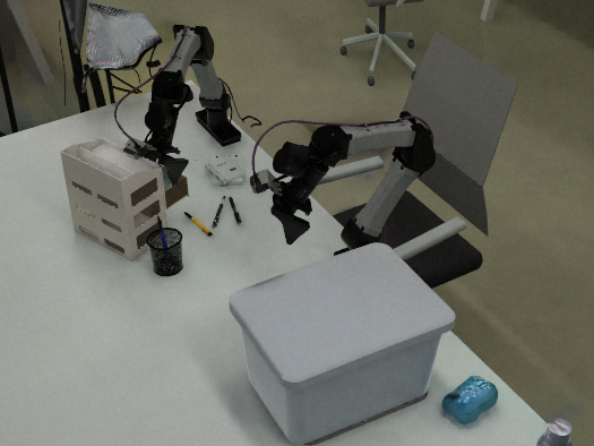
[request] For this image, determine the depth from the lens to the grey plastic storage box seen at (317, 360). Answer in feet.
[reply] Close to 7 feet.
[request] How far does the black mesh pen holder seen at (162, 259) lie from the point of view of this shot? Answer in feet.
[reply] 9 feet, roughly.
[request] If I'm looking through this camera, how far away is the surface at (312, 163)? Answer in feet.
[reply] It's about 8 feet away.
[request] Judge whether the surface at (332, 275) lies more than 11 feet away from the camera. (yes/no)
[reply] No.
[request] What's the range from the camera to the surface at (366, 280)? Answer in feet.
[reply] The surface at (366, 280) sits about 8 feet away.
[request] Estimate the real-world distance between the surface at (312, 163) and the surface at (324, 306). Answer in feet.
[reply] Roughly 1 foot.
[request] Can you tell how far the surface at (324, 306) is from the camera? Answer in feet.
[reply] 7 feet from the camera.
